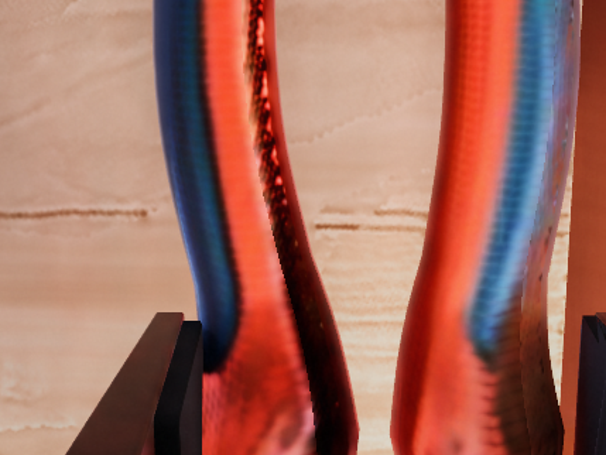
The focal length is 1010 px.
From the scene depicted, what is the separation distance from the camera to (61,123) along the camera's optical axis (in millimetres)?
200

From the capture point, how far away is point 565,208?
0.665 ft

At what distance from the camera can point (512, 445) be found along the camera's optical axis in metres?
0.14

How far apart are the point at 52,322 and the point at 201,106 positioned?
80 mm

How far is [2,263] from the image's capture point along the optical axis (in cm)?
20.2

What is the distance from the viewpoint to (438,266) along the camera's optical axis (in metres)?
0.15

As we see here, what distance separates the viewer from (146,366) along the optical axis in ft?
0.43

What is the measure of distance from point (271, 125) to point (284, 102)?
0.06 m

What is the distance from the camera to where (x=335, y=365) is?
14.9 cm

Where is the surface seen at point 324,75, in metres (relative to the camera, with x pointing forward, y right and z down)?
(0.200, 0.004, -0.030)

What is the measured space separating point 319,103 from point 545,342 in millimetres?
72

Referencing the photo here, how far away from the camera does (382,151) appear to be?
0.20m

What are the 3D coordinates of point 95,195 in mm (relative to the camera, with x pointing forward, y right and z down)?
(201, -41, -6)

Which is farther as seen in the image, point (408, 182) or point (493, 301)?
point (408, 182)

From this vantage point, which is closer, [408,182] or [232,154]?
[232,154]

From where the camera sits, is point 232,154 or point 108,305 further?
point 108,305

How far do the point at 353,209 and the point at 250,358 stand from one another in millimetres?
65

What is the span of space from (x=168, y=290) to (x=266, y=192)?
6.5 centimetres

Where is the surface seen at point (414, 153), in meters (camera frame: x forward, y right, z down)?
(0.201, 0.022, -0.015)

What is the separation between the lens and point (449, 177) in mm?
149

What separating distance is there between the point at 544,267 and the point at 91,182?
9.5 centimetres
